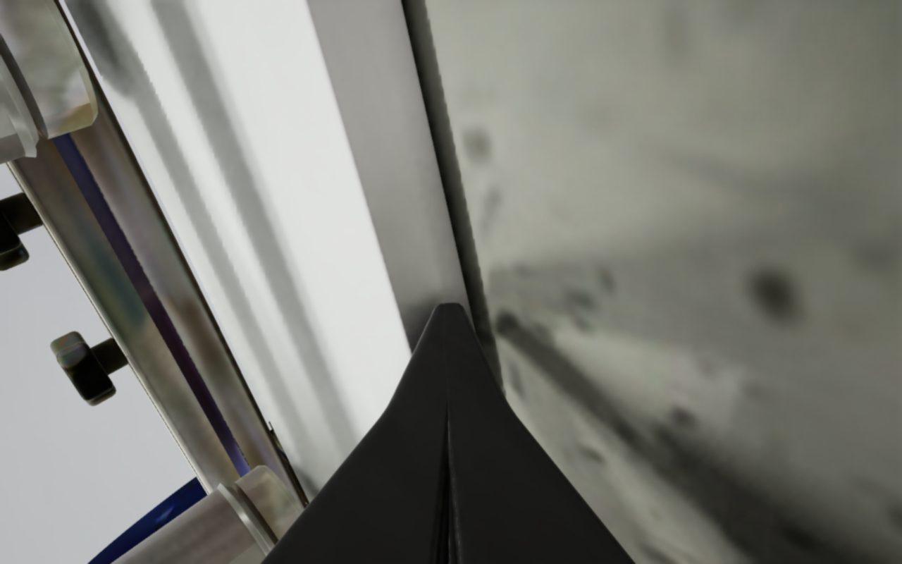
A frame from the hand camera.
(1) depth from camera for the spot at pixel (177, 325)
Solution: 29.6 cm
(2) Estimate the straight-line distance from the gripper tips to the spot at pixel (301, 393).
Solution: 8.9 cm
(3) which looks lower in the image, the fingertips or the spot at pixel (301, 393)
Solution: the spot at pixel (301, 393)
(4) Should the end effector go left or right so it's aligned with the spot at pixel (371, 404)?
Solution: left
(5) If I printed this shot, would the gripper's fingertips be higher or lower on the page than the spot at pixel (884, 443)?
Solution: higher
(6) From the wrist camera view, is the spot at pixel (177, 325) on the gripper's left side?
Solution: yes
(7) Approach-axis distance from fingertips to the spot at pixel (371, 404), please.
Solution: 0.7 cm
